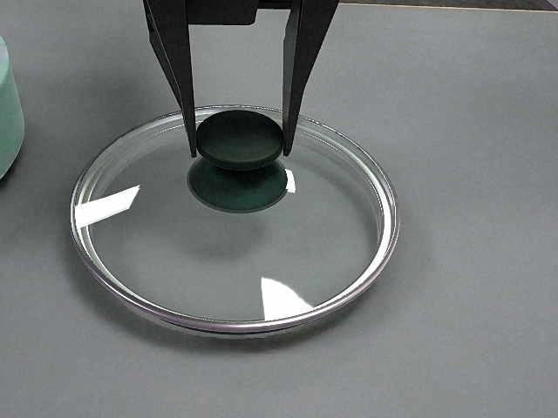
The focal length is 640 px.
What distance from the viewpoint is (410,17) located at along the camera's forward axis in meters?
0.70

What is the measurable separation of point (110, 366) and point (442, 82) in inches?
15.89

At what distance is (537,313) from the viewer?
0.36 metres

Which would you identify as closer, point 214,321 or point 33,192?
point 214,321

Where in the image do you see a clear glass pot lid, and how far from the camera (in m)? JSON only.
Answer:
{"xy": [229, 214], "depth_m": 0.353}

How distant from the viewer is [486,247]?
1.333ft

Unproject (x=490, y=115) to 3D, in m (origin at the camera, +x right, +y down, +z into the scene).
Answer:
(0.180, -0.080, 0.540)

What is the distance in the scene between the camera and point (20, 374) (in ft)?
1.03

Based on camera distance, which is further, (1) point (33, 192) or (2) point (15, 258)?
(1) point (33, 192)

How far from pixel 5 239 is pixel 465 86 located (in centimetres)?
40.8

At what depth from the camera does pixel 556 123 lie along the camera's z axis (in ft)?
1.76

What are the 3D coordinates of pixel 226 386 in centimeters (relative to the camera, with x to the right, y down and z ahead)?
(-2.6, 8.8, 31.4)

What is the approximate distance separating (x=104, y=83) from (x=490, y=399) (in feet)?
1.31

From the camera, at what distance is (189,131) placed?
1.105ft

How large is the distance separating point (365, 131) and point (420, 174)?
0.07m

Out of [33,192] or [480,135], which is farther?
[480,135]

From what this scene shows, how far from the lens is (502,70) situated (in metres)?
0.61

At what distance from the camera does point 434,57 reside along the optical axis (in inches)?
24.59
